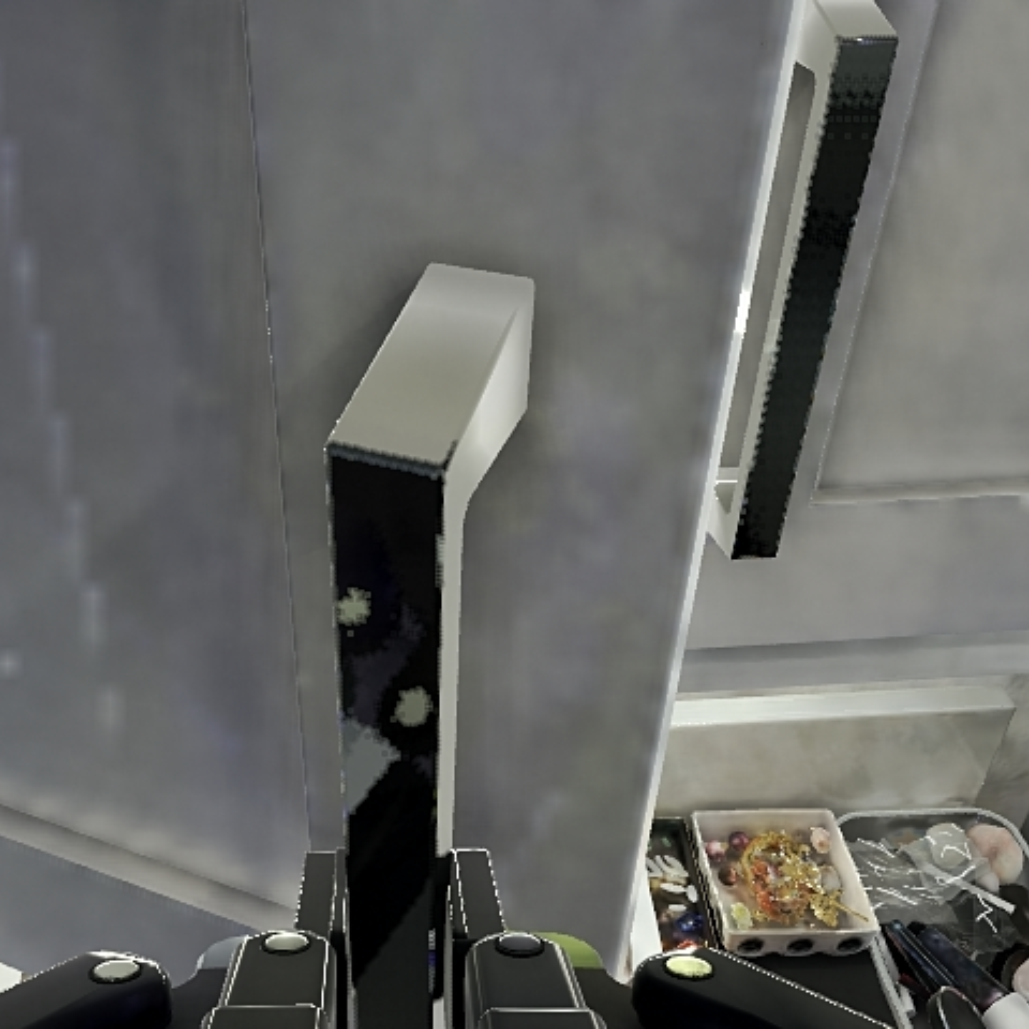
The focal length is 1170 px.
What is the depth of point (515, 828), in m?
0.186
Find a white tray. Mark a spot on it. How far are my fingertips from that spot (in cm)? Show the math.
Where the fingertips would meet: at (398, 912), depth ≈ 17.9 cm
White tray: at (802, 935), depth ≈ 81.0 cm
Forward = object depth − fingertip depth = 81.0 − 17.9 = 63.1 cm
Right of the fingertips ≈ 28.7 cm
Down from the fingertips ≈ 23.1 cm
Straight-line distance = √(forward² + right² + down²) = √(63.1² + 28.7² + 23.1²) = 73.1 cm
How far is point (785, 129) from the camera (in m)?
0.280
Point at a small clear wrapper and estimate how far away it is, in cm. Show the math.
Pixel: (944, 862)
Edge pixels: (919, 874), (973, 842)
Span in pixels = √((973 − 919)² + (874 − 842)²) = 63 px
True span ≈ 4.7 cm
Depth = focal length × true span / span in pixels = 1170 × 4.7 / 63 = 87.3 cm
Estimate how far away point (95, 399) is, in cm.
17.9
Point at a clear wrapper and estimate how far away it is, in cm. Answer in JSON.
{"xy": [961, 920], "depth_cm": 85.5}
